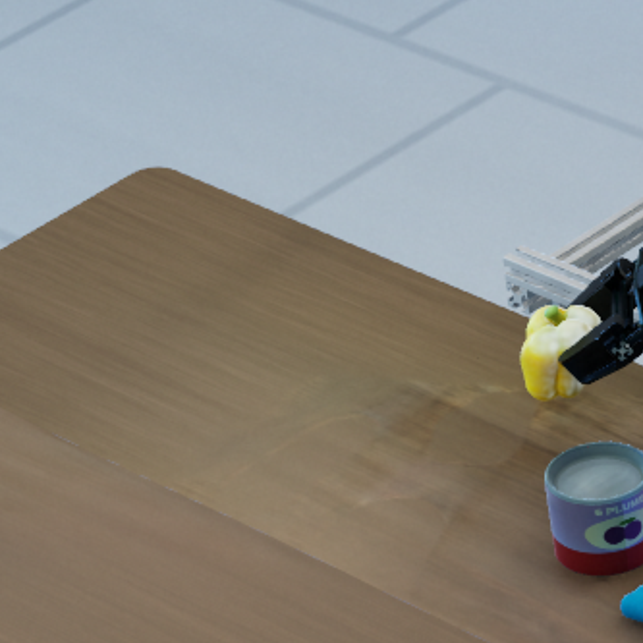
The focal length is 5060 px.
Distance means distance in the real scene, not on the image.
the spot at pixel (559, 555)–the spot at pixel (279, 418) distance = 0.26 m
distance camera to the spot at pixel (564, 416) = 3.22 m
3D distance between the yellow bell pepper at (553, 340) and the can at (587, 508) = 0.12 m
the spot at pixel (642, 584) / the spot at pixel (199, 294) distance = 0.48 m
